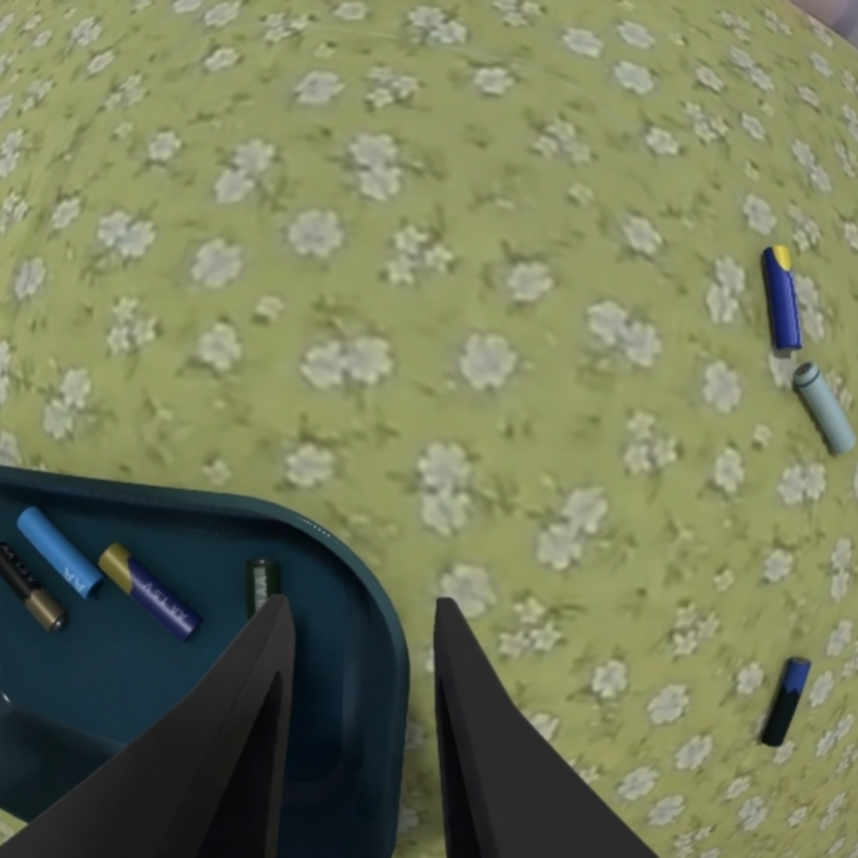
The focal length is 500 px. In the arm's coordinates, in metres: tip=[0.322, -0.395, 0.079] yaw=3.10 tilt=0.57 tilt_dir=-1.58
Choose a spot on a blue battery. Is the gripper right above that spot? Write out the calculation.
Blue battery: at (782, 261)
Where the gripper would land: (372, 575)
Gap right in the picture ≈ 0.185 m
Gap up in the picture ≈ 0.117 m
Picture right, in the arm's axes = (cos(yaw), sin(yaw)) = (cos(3.10), sin(3.10)) = (-0.999, 0.042)
Picture up, in the arm's axes = (-sin(yaw), cos(yaw)) = (-0.042, -0.999)
Move = gap right × picture right + gap up × picture up = 0.185 × (-0.999, 0.042) + 0.117 × (-0.042, -0.999) = (-0.190, -0.109) m
New position = tip + move = (0.322, -0.395) + (-0.190, -0.109) = (0.132, -0.504) m
Length of the move = √((-0.190)² + (-0.109)²) = 0.219 m
Lined up (within 0.02 m)? 0.219 ≥ 0.02, so no
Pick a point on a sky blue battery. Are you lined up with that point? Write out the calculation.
Sky blue battery: at (42, 529)
Where the gripper would land: (372, 575)
Gap right in the picture ≈ -0.151 m
Gap up in the picture ≈ -0.005 m, after correcting for the viewing angle (in raw pixels, the point is above the landing spot)
Picture right, in the arm's axes = (cos(yaw), sin(yaw)) = (cos(3.10), sin(3.10)) = (-0.999, 0.042)
Picture up, in the arm's axes = (-sin(yaw), cos(yaw)) = (-0.042, -0.999)
Move = gap right × picture right + gap up × picture up = -0.151 × (-0.999, 0.042) + (-0.005) × (-0.042, -0.999) = (0.151, -0.001) m
New position = tip + move = (0.322, -0.395) + (0.151, -0.001) = (0.473, -0.396) m
Length of the move = √(0.151² + (-0.001)²) = 0.151 m
Lined up (within 0.02 m)? 0.151 ≥ 0.02, so no
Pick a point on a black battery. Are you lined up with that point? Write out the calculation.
Black battery: at (782, 715)
Where the gripper would land: (372, 575)
Gap right in the picture ≈ 0.203 m
Gap up in the picture ≈ -0.107 m
Picture right, in the arm's axes = (cos(yaw), sin(yaw)) = (cos(3.10), sin(3.10)) = (-0.999, 0.042)
Picture up, in the arm's axes = (-sin(yaw), cos(yaw)) = (-0.042, -0.999)
Move = gap right × picture right + gap up × picture up = 0.203 × (-0.999, 0.042) + (-0.107) × (-0.042, -0.999) = (-0.198, 0.115) m
New position = tip + move = (0.322, -0.395) + (-0.198, 0.115) = (0.124, -0.280) m
Length of the move = √((-0.198)² + 0.115²) = 0.229 m
Lined up (within 0.02 m)? 0.229 ≥ 0.02, so no
